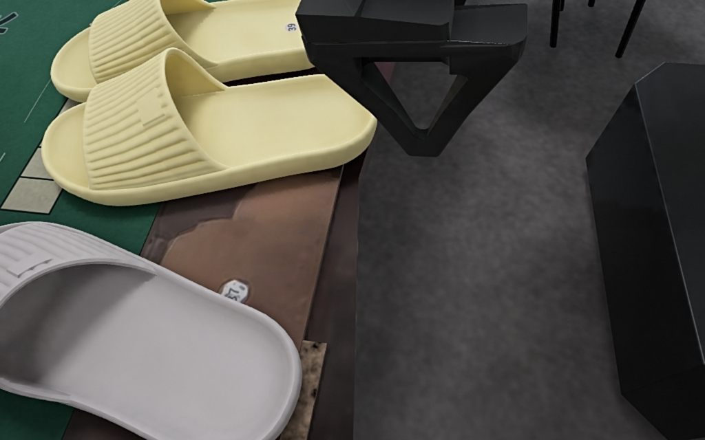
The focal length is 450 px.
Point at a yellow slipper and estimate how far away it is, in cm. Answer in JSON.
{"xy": [216, 139], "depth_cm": 35.5}
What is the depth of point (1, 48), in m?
0.446
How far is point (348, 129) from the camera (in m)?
0.358
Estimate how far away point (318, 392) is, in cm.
28.1
